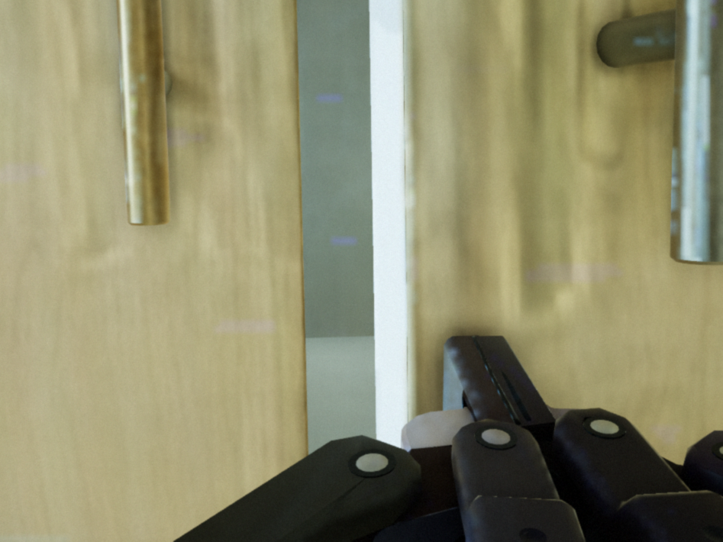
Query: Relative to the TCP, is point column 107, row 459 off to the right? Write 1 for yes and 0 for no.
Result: 0
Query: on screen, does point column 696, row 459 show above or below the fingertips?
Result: In the picture, point column 696, row 459 is below the fingertips.
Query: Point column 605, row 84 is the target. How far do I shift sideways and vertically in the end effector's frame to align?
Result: In the tool frame, pointing the fingers straight at point column 605, row 84 calls for a shift of 2.8 centimeters to the right and 5.4 centimeters up.
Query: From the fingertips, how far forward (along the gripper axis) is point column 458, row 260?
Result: Around 0.7 centimeters to go.
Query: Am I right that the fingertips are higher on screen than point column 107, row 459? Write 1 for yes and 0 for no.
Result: 1.
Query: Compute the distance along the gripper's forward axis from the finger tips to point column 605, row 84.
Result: It's 2.2 centimeters.
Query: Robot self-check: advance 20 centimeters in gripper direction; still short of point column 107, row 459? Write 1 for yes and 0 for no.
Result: 0
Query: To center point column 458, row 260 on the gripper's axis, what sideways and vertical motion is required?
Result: In the end effector's frame, pointing the fingers straight at point column 458, row 260 calls for a shift of 0.3 centimeters to the left and 2.2 centimeters up.
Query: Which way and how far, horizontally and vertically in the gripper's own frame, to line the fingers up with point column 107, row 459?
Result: It's 9.5 centimeters to the left and 7.3 centimeters down in the gripper's frame.
